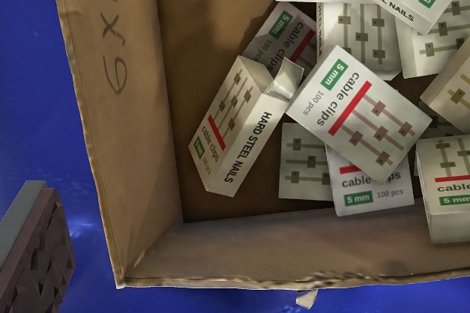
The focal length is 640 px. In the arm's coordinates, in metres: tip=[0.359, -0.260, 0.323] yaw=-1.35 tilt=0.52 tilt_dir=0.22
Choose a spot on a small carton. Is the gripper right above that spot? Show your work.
Small carton: at (354, 93)
Spot straight below the gripper: (298, 127)
Offset right in the picture ≈ 0.040 m
Offset up in the picture ≈ 0.027 m
Picture right, in the arm's axes = (cos(yaw), sin(yaw)) = (cos(-1.35), sin(-1.35)) = (0.219, -0.976)
Picture up, in the arm's axes = (-sin(yaw), cos(yaw)) = (0.976, 0.219)
Move = offset right * picture right + offset up * picture up = 0.040 * (0.219, -0.976) + 0.027 * (0.976, 0.219) = (0.035, -0.033) m
Target = tip + move = (0.359, -0.260) + (0.035, -0.033) = (0.394, -0.293) m
Length of the move = sqrt(0.035^2 + (-0.033)^2) = 0.048 m
Lined up (within 0.02 m)? 0.048 >= 0.02, so no
